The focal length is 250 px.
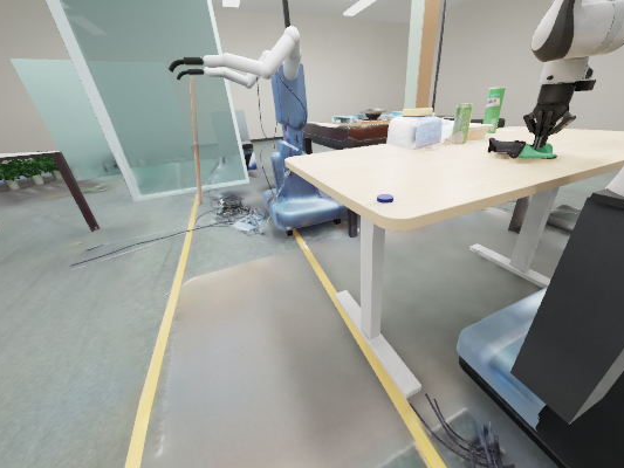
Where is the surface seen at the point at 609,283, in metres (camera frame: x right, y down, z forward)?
(0.565, 0.091, 0.392)

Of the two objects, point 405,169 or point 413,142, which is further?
point 413,142

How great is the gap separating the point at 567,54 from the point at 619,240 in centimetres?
44.0

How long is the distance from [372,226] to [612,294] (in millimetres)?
532

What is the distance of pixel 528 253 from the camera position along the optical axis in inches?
46.96

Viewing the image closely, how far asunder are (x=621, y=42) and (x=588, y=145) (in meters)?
0.42

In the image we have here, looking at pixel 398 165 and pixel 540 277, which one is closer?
pixel 398 165

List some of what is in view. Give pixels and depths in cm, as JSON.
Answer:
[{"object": "green drink can", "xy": [461, 118], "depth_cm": 89.0}, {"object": "green chips tube", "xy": [492, 114], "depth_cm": 109.4}]

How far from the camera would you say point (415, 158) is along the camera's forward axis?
78.5 centimetres

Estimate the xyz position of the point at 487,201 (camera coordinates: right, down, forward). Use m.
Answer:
(0.364, -0.063, 0.447)

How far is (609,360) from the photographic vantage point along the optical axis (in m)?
0.41

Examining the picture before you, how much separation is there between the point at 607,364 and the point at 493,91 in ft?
3.81

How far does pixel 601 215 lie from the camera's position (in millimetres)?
384

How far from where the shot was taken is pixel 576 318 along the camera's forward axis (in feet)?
1.49

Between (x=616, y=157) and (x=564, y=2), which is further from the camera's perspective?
(x=616, y=157)

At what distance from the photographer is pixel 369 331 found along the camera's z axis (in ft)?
3.30

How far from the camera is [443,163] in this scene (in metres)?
0.70

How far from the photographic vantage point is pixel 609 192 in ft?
1.23
